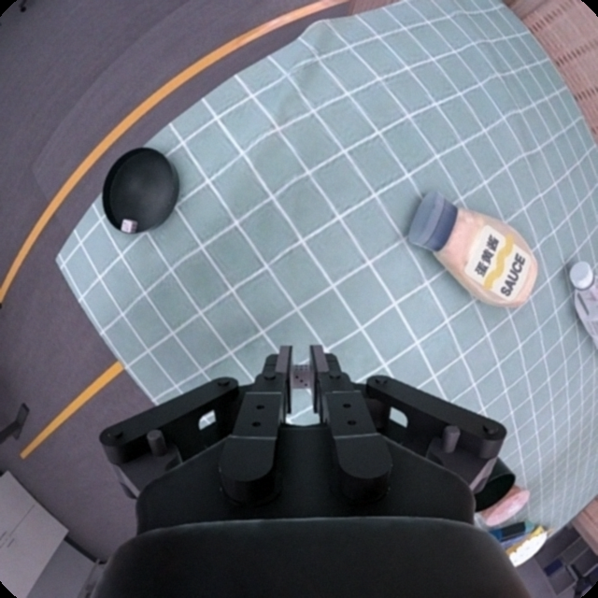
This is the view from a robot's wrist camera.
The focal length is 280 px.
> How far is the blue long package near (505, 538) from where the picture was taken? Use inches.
12.7
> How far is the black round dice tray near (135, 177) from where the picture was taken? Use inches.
8.9
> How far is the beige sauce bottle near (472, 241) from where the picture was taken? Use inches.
8.1
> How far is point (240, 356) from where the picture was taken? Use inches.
10.5
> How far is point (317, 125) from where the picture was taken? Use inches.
8.7
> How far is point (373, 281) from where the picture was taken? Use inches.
9.9
